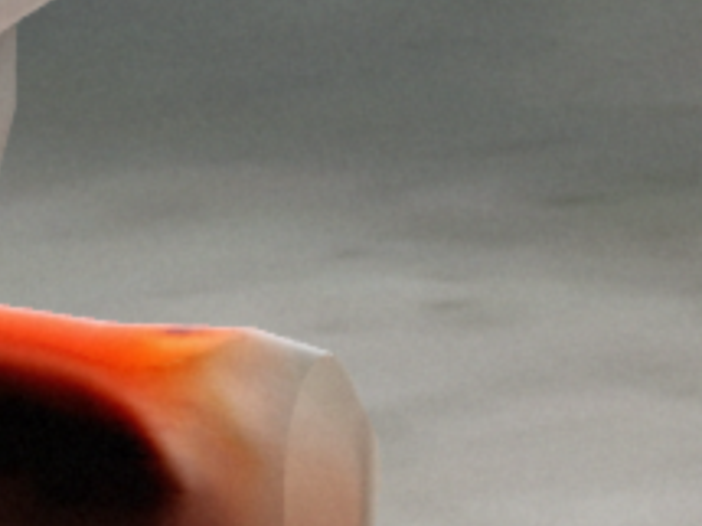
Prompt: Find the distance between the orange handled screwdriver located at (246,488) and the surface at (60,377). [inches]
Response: The orange handled screwdriver located at (246,488) and the surface at (60,377) sit about 0.8 inches from each other.

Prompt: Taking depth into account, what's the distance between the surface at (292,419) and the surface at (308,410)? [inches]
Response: Straight-line distance, the surface at (292,419) to the surface at (308,410): 0.1 inches.

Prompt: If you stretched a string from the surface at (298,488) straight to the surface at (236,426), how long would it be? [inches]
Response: The real-world distance between the surface at (298,488) and the surface at (236,426) is approximately 0.3 inches.

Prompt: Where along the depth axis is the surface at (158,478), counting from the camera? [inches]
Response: The z-distance from the camera to the surface at (158,478) is 19.1 inches.

